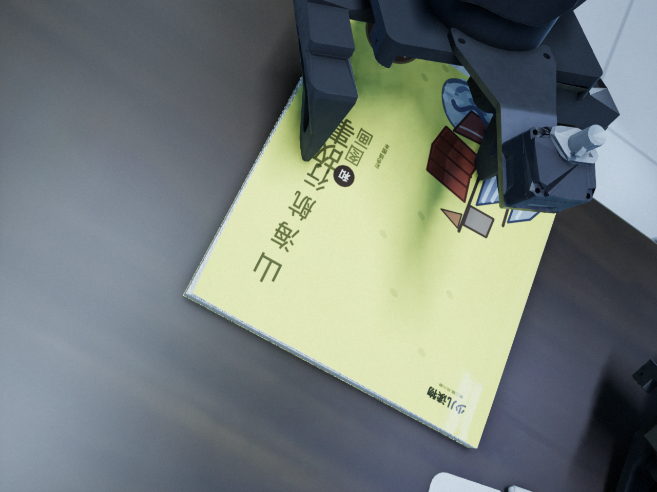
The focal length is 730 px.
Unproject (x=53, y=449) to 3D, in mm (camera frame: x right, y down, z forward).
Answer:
(-117, 87, 313)

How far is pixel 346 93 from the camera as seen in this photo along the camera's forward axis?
0.30 meters

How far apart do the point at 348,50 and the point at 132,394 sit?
0.18m

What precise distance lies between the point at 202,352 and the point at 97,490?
7.4 centimetres

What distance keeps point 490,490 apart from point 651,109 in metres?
1.37

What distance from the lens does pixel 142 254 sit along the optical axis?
1.133 ft

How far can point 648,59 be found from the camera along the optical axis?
1578 mm

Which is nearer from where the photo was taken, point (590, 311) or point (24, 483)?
point (24, 483)

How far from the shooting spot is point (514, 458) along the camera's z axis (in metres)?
0.39

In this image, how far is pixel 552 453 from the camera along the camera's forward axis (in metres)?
0.40

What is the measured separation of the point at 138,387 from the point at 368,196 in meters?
0.15

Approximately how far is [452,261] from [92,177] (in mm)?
189

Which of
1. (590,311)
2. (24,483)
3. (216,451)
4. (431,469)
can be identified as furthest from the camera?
(590,311)

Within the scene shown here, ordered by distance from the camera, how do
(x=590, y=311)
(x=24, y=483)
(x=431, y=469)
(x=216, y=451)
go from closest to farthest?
(x=24, y=483)
(x=216, y=451)
(x=431, y=469)
(x=590, y=311)

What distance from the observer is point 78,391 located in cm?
32.2

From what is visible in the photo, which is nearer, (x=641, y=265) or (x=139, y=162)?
(x=139, y=162)

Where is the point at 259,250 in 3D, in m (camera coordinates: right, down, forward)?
(-0.033, 0.002, 0.356)

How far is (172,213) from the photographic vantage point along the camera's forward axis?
355mm

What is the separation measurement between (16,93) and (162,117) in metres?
0.07

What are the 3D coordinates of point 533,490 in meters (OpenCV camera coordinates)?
(0.110, 0.131, 0.393)

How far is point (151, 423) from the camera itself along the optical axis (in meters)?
0.33

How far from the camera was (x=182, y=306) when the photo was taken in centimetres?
34.7
